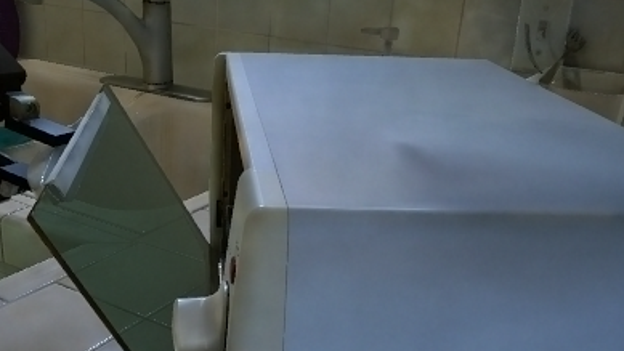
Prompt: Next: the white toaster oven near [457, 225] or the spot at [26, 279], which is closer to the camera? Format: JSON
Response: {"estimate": "white toaster oven near [457, 225]"}

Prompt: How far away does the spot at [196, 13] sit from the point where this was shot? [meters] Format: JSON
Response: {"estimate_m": 1.322}

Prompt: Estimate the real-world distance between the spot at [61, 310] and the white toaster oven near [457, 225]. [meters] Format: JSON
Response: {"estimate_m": 0.402}

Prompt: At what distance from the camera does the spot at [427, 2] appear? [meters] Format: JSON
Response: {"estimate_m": 1.113}

